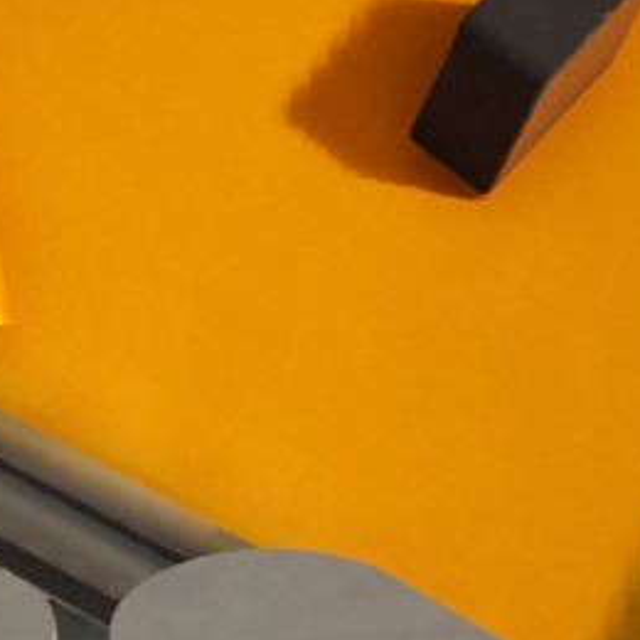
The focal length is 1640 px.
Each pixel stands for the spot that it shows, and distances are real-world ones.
- Measure how far the spot at pixel column 328, row 262 and the spot at pixel column 508, row 478 are from each other. No need to be exact. Answer in a sentence.
- That's roughly 3 centimetres.
- Depth estimate for the small black block near column 552, row 48, please. No need to be exact. Answer in a sentence.
- The depth is 15 centimetres.
- What distance is the spot at pixel column 579, row 397 from the camera at? No need to be exact. Answer in a sentence.
- I'd estimate 16 centimetres.
- How far back from the lens is the spot at pixel column 508, row 478? No need to be exact. Tell me briefly.
- 15 centimetres or so.
- Roughly how far is the spot at pixel column 564, row 508 from the small black block near column 552, row 48 in the actual scene? No need to be exact. Tell me briefly.
- Best guess: 4 centimetres.
- If you stretched a string from the spot at pixel column 323, row 8 straight to the spot at pixel column 380, row 294, how long would it be? No need to be exact. Tell me briefly.
- 3 centimetres or so.
- How far back from the lens is the spot at pixel column 323, row 8? No need to be exact. Tell me briefly.
- Estimated at 17 centimetres.
- how far away is the spot at pixel column 579, row 397 from the spot at pixel column 333, row 139
No need to be exact. Tell me briefly.
- ~4 centimetres
